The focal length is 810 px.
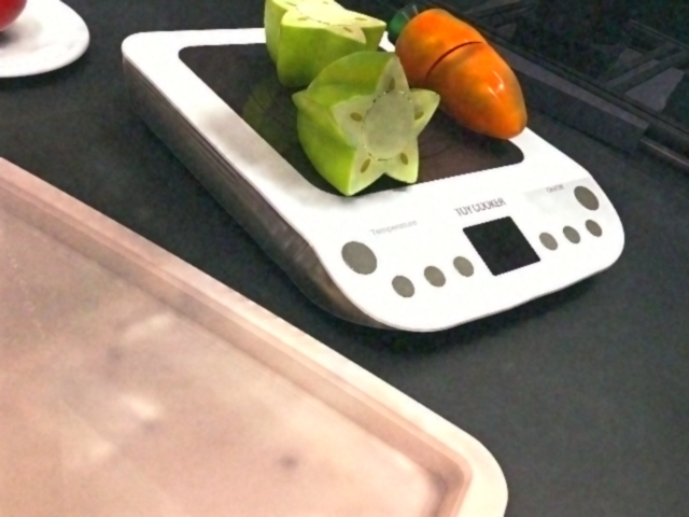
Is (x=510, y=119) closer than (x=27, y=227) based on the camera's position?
No

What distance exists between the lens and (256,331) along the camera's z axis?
246mm

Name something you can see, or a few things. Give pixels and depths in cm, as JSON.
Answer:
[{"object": "green starfruit", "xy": [340, 123], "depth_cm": 25.7}, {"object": "toy carrot", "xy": [409, 27], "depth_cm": 34.6}]

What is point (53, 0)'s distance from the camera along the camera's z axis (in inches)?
15.48

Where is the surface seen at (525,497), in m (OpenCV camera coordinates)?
(0.053, 0.069, 0.237)

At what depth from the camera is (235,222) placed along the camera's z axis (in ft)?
1.006

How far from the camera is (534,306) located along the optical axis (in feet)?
1.035

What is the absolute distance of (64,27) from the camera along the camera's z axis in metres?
0.380

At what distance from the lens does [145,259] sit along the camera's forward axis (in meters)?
0.257

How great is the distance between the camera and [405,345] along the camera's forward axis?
27.6cm

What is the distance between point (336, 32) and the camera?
0.310 metres

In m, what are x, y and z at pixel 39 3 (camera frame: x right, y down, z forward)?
(-0.147, -0.123, 0.392)

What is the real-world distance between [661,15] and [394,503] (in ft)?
1.888

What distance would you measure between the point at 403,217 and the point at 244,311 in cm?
6.6

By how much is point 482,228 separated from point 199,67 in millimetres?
131

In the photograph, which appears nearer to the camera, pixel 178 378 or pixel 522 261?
pixel 178 378

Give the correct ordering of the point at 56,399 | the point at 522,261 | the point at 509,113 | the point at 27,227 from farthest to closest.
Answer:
the point at 509,113, the point at 522,261, the point at 27,227, the point at 56,399

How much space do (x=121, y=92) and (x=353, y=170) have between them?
5.78 inches
